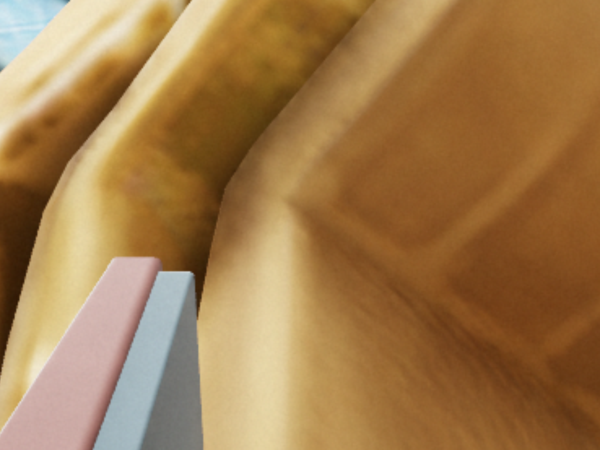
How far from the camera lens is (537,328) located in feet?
0.514

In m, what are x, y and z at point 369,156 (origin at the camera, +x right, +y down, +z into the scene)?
(0.008, -0.008, 0.121)

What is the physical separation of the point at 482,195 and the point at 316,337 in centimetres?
3.2

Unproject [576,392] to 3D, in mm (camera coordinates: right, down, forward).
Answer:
(44, 27, 172)

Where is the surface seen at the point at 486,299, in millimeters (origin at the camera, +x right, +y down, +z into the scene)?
(26, 10, 147)

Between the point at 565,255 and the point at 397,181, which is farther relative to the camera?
the point at 565,255

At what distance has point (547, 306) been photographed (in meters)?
0.154

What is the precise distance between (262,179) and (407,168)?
17 mm

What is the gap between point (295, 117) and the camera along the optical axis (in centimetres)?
12.2

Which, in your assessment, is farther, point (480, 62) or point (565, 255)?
point (565, 255)

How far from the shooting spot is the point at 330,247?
0.125 meters

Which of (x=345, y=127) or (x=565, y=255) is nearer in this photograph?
(x=345, y=127)

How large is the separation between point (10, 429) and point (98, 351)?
0.011 m

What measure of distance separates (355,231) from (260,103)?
19 mm

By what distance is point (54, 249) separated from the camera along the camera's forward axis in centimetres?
11.9

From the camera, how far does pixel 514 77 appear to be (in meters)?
0.125

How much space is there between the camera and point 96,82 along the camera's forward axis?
12.1cm

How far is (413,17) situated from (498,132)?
0.021 m

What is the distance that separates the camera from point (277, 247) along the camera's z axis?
0.383ft

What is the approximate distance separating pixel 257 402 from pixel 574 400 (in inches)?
3.27

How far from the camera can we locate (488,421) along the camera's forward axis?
0.148 metres
